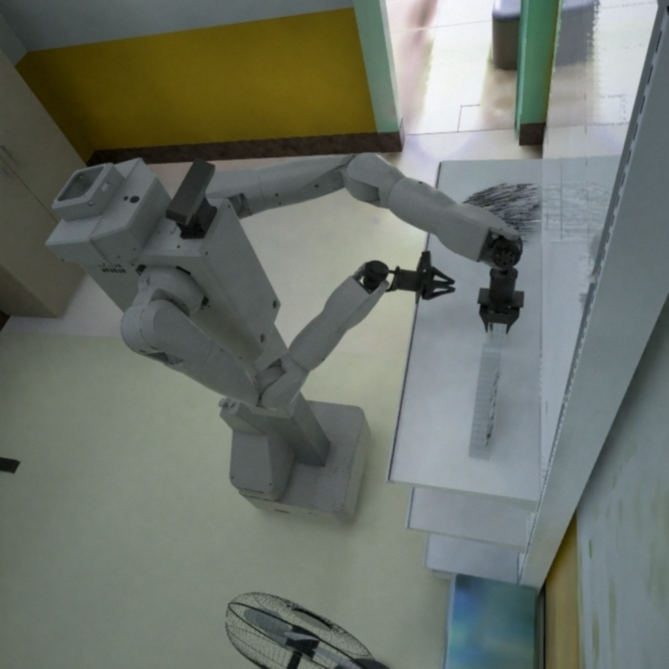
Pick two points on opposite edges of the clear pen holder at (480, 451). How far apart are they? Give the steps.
True size ≈ 30.7 cm
Edges: (478, 458), (491, 344)
Apparent size = √((491 − 478)² + (458 − 344)²) = 115 px
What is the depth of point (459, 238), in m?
1.22
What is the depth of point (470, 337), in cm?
151.6
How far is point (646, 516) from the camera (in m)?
0.71
